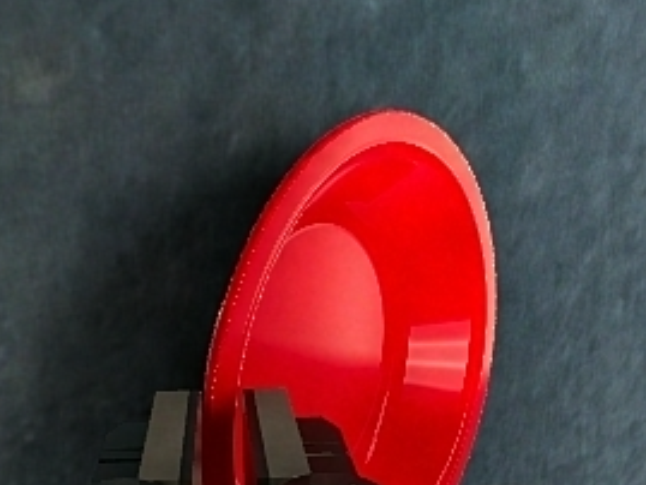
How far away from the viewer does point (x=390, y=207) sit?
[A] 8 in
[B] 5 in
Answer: A
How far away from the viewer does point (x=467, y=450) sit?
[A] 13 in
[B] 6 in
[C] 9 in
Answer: C
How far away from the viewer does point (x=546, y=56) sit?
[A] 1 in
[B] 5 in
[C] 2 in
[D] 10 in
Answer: D
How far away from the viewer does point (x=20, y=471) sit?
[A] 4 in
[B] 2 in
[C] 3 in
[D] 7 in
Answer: D
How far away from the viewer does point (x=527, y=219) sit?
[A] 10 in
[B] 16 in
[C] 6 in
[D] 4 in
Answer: A
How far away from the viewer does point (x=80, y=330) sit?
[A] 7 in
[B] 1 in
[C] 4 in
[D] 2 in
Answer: A
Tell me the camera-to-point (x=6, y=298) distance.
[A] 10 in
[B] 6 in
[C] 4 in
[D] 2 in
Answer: B
